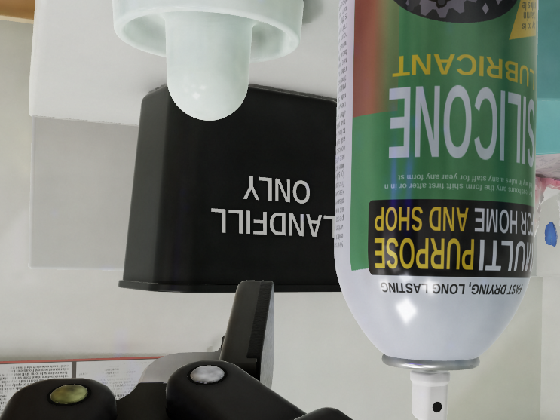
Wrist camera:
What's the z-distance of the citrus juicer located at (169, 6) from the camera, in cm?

37.2 cm.

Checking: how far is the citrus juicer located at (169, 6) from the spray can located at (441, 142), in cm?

19.8 cm.

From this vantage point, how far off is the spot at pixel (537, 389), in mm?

964 mm.

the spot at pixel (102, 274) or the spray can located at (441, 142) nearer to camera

The spray can located at (441, 142).

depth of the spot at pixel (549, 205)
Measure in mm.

948 mm.

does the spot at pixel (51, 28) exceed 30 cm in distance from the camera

Yes.

